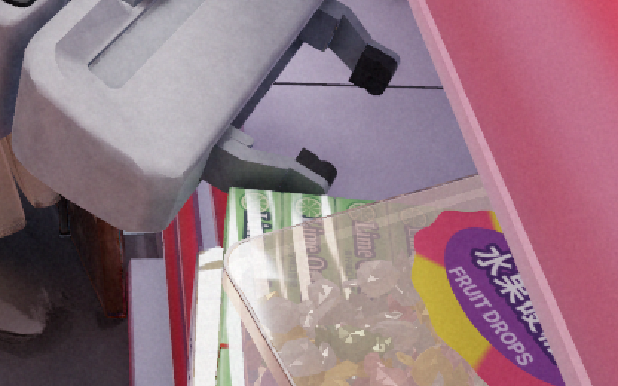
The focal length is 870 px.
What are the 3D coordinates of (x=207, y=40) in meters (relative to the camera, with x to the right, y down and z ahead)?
(-0.041, -0.062, 0.358)

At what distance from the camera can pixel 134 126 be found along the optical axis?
0.313m

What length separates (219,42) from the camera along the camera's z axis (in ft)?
1.181

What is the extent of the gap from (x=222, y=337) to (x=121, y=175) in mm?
68

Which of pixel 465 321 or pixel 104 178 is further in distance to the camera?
pixel 104 178

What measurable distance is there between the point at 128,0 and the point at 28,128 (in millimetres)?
71

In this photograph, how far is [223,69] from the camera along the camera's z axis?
350 millimetres

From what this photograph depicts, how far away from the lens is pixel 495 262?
0.825 ft

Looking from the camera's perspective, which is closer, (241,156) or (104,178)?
(104,178)

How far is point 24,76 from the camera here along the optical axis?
0.310m

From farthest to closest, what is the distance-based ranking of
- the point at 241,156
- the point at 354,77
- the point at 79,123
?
the point at 354,77, the point at 241,156, the point at 79,123

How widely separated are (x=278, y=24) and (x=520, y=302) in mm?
188

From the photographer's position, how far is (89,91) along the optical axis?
0.314 m

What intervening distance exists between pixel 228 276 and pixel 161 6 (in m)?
0.171

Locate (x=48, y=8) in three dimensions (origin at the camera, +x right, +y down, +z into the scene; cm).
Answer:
(-9.5, -6.8, 32.3)

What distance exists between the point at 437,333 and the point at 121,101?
15.4 cm

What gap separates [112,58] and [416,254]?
15.4 centimetres

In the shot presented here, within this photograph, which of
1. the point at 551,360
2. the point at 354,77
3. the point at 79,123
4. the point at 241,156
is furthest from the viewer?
the point at 354,77

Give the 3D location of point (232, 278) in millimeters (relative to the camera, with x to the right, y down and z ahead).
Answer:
(-20, 23, 231)

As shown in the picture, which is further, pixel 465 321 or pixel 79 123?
pixel 79 123

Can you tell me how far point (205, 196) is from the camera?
89.6 centimetres

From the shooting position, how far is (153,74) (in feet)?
1.097

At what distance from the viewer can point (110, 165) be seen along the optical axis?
306 mm
